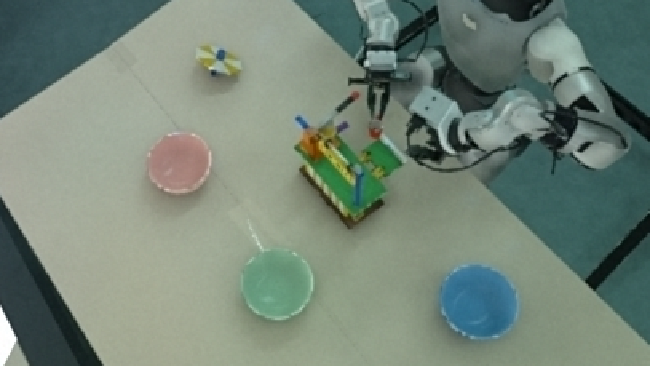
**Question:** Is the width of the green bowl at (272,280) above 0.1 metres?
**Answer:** Yes

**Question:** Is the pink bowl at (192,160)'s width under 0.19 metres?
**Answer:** Yes

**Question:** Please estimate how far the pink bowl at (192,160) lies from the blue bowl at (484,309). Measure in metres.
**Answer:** 0.63

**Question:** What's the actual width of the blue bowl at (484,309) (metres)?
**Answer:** 0.13

